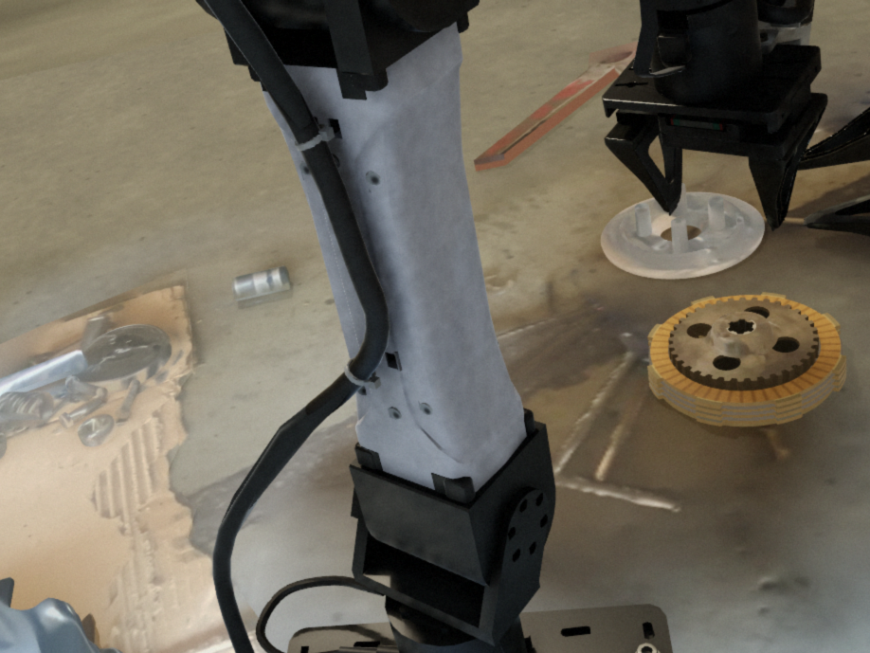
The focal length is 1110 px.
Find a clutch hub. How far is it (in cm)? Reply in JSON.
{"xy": [746, 340], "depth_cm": 70.4}
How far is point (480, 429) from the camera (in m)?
0.47
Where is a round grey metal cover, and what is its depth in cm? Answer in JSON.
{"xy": [135, 355], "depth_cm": 92.3}
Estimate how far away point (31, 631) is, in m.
0.56
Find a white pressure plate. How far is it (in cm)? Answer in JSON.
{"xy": [647, 258], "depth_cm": 85.4}
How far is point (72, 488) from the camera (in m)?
0.82
